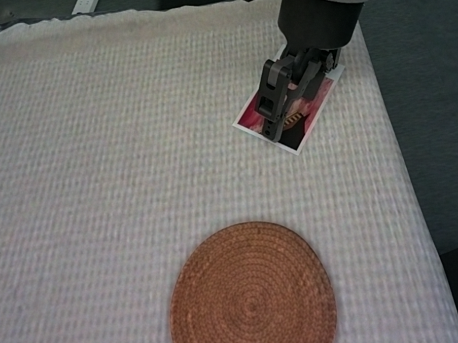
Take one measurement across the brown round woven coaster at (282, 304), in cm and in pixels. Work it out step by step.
Physical span ~ 15.9 cm
Edge pixels: (171, 301), (335, 301)
Span in pixels = 335 - 171 = 164 px
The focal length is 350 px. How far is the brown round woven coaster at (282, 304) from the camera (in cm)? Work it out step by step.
Distance = focal length * physical span / span in pixels = 350 * 15.9 / 164 = 33.9 cm
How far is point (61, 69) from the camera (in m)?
0.512
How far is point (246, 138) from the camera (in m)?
0.428
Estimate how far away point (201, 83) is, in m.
0.474
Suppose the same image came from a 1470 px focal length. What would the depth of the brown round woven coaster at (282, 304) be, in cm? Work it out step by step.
Distance = focal length * physical span / span in pixels = 1470 * 15.9 / 164 = 142.5 cm
